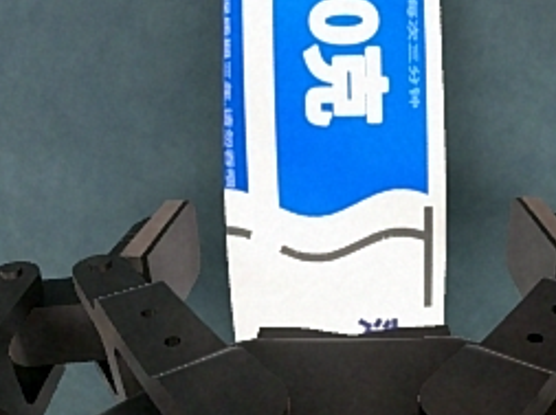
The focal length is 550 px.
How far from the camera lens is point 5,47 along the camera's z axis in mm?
178

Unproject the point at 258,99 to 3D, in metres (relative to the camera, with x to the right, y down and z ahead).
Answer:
(-0.005, -0.027, 0.136)

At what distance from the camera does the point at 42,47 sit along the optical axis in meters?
0.18

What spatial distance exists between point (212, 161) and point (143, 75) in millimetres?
36

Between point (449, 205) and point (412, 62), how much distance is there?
2.58 inches

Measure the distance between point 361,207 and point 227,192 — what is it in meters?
0.04

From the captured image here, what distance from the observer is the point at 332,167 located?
0.14 m

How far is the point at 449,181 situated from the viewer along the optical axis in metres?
0.17

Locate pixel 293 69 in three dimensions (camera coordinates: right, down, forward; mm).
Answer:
(4, -34, 132)

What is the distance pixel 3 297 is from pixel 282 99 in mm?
80

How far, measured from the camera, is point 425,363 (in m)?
0.08

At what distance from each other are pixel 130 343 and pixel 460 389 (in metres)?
0.04

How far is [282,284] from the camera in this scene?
0.506 ft

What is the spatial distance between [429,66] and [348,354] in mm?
78

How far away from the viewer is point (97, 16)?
0.17 metres

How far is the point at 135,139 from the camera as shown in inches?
7.21

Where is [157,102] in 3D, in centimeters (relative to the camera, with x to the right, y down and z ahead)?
(-4.1, -3.4, 17.7)

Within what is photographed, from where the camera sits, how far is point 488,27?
0.506 ft
